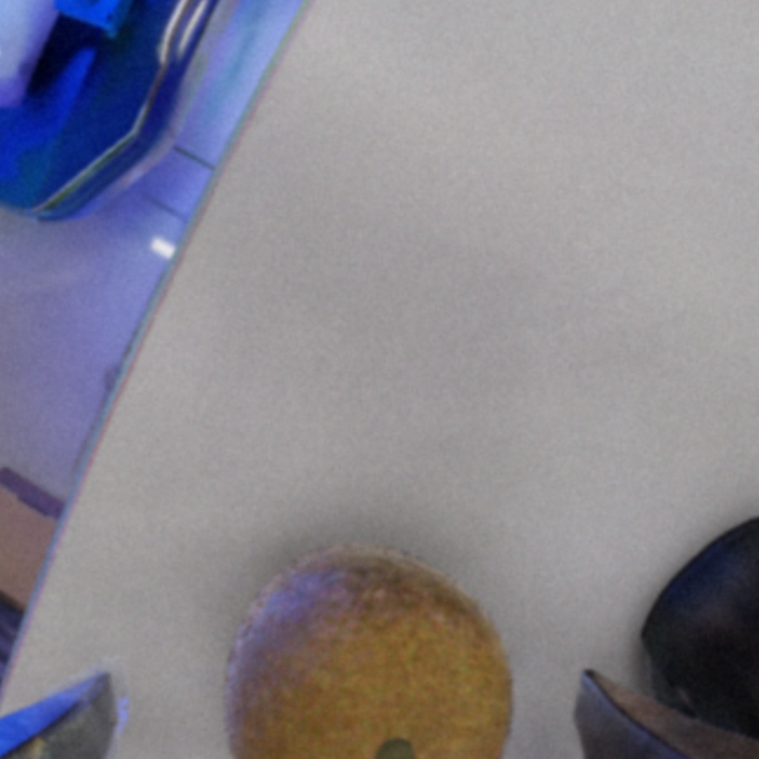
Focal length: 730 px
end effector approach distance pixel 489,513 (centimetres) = 3.3
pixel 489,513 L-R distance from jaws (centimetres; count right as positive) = 3.1
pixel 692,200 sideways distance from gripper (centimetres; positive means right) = 7.4
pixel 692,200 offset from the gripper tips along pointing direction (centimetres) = 3.6
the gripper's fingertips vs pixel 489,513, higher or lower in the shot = lower
